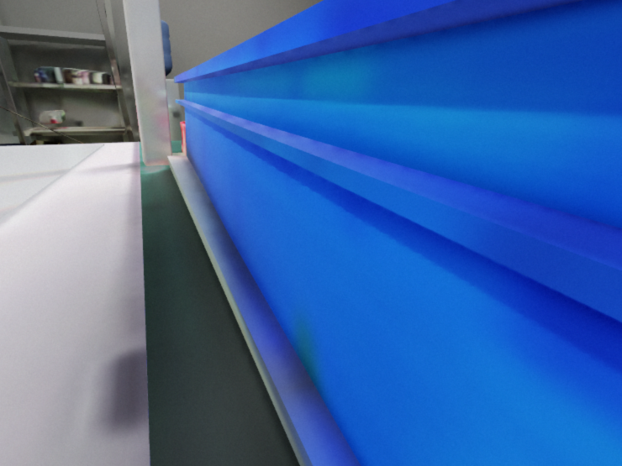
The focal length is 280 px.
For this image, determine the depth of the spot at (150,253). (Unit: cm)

20.3 centimetres

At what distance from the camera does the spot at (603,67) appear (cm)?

3.7 centimetres

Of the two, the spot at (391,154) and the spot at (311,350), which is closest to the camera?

The spot at (391,154)

